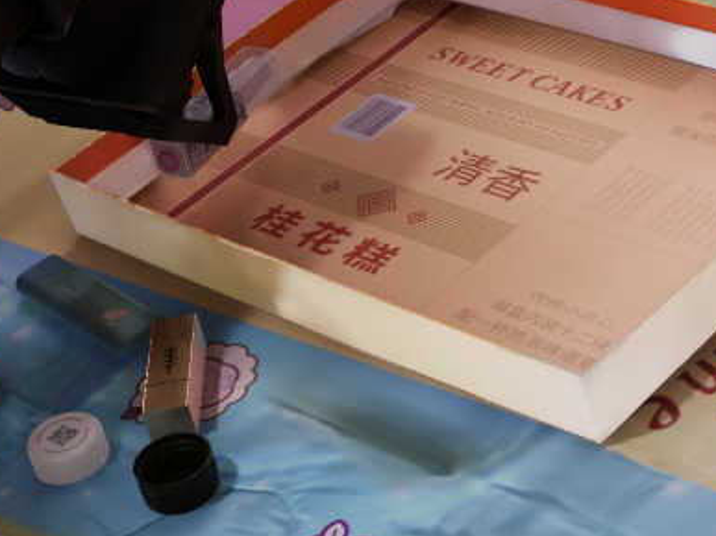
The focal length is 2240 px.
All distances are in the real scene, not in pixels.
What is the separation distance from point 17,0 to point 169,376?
0.518 ft

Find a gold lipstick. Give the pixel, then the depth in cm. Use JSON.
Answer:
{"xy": [169, 341], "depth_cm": 89.6}

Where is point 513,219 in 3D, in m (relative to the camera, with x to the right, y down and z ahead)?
(0.065, -0.020, 0.937)

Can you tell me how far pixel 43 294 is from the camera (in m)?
0.95

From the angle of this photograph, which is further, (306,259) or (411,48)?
(411,48)

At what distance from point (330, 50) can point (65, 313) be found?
0.22 metres

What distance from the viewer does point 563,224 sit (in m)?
0.93

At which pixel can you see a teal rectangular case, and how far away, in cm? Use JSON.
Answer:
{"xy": [124, 328], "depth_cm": 92.0}

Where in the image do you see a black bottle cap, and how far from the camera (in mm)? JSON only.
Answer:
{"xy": [167, 464], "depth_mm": 855}

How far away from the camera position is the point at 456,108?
1017 millimetres

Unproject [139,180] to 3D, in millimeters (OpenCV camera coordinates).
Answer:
(-99, -40, 1021)

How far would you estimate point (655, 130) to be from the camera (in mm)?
967

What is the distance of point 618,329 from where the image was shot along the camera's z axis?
86.4cm

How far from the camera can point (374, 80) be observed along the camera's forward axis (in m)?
1.05

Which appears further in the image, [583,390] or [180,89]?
[180,89]

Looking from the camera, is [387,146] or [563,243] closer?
[563,243]

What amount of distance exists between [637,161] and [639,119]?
3.3 cm

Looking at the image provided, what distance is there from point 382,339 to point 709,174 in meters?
0.16

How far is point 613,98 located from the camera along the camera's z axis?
3.264ft

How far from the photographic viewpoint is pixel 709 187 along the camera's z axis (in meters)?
0.93
